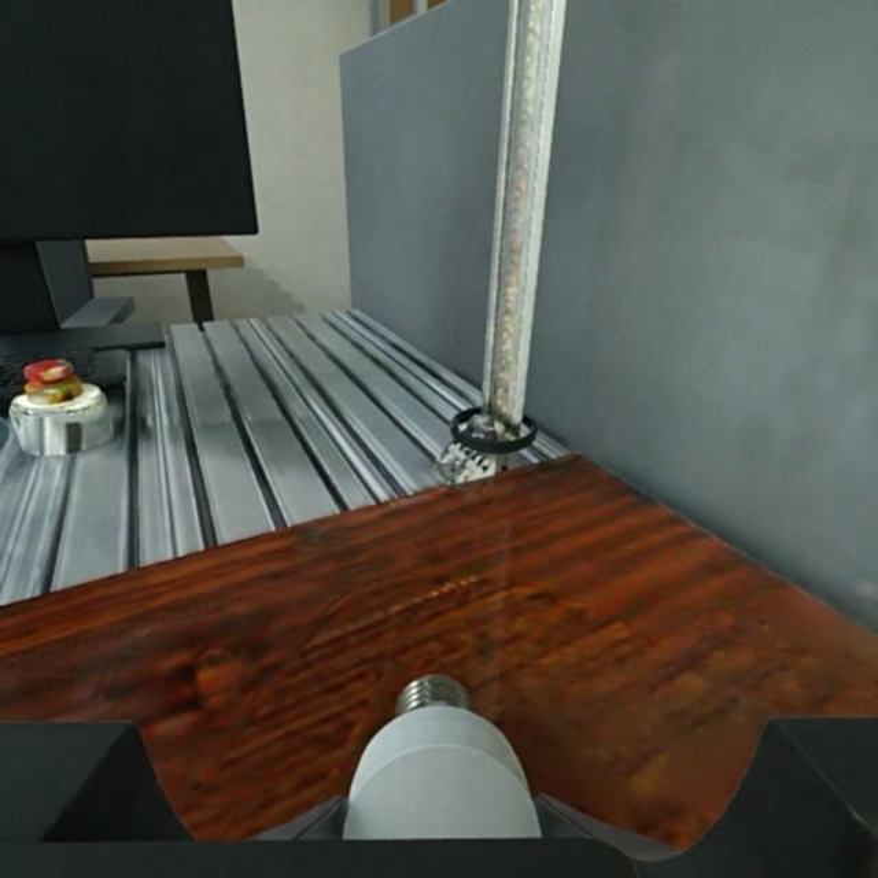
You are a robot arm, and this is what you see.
Prompt: How far is the emergency stop button from where the fingertips are?
Options: 67.2 cm | 38.1 cm
Response: 38.1 cm

